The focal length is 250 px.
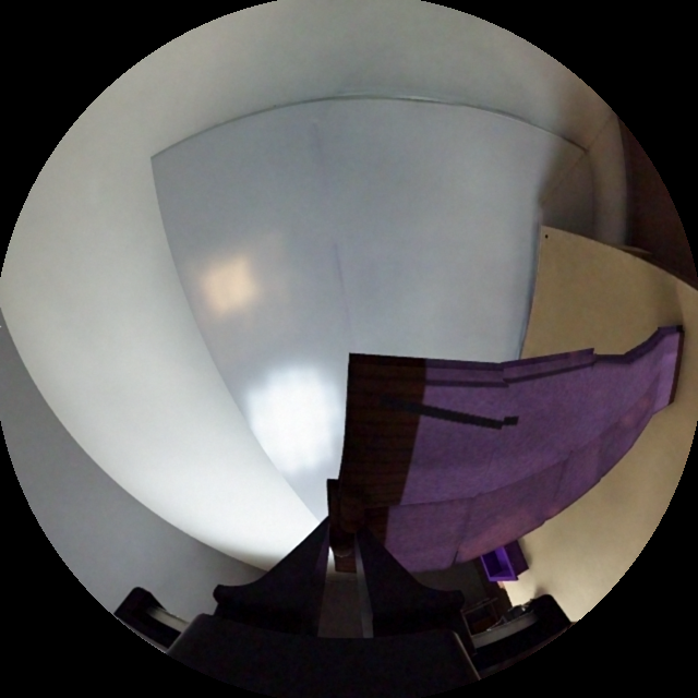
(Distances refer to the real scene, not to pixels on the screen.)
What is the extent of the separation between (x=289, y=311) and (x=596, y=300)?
573 millimetres

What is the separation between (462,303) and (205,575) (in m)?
1.964

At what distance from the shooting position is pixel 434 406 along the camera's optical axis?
101 millimetres

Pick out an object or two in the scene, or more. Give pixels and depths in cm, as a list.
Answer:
- purple cloth (518,467): 11.0 cm

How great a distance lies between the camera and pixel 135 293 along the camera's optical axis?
1.136 ft

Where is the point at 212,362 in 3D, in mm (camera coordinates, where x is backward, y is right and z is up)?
(-452, -282, -28)

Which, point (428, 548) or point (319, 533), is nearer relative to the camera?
point (319, 533)

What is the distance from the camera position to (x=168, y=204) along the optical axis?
285 millimetres

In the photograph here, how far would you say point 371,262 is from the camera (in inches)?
15.95

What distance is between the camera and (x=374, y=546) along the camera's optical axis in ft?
0.274

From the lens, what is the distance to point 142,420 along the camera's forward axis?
497 mm

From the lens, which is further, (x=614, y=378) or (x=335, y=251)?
(x=335, y=251)

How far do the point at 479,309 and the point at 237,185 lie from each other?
0.531 metres

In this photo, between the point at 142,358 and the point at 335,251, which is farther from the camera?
the point at 142,358

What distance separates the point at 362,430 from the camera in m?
0.105

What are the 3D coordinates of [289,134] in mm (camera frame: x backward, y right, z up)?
(-272, -93, 335)

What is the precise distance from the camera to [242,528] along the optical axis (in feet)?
2.977

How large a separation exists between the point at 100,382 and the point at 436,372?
0.779 m
